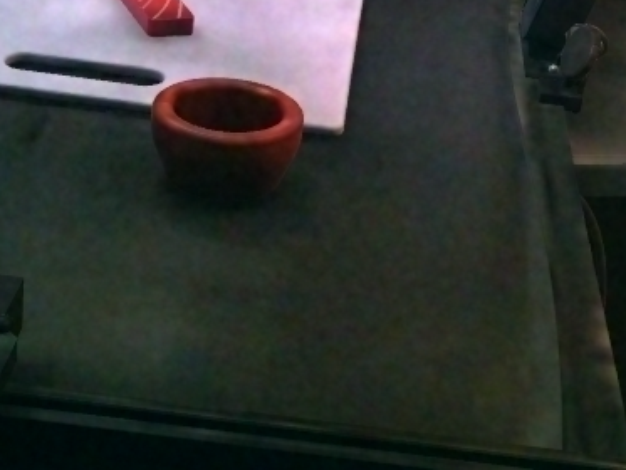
Does the small reddish-brown bowl located at (235, 141) fit in 9.9 cm of space side to side? Return a boolean.
Answer:
True
Distance of the small reddish-brown bowl located at (235, 141) from the lens?
Answer:
About 67.1 cm from the camera.
